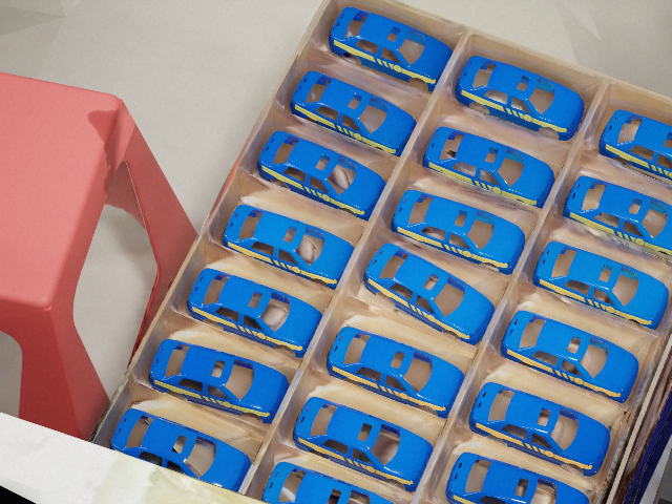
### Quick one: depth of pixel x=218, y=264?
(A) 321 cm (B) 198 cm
(B) 198 cm

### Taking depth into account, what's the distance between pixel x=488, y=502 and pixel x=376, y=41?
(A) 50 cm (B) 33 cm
(A) 50 cm

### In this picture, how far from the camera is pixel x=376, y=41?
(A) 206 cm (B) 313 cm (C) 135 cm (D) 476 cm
(A) 206 cm

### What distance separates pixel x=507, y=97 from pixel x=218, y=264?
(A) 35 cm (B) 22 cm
(A) 35 cm

